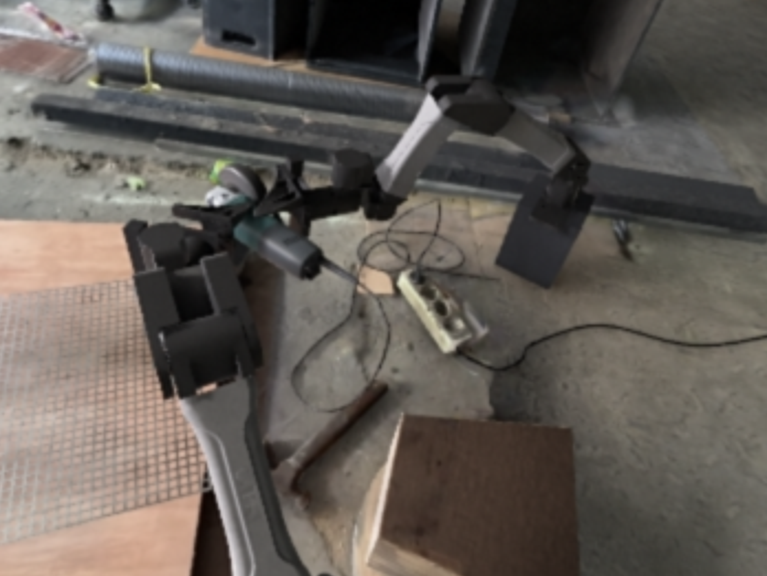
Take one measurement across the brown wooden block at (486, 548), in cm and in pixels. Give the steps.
Real size ~ 30.2 cm
Edges: (352, 548), (579, 548)
Size in the image = 579 - 352 = 227 px
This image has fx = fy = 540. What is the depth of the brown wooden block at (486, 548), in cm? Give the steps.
Distance from the camera = focal length * real size / size in the image = 540 * 30.2 / 227 = 71.8 cm
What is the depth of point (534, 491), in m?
0.739
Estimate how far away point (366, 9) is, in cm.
210.5
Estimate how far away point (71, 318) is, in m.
0.926
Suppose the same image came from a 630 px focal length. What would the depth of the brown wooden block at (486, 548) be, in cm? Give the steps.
Distance from the camera = focal length * real size / size in the image = 630 * 30.2 / 227 = 83.8 cm
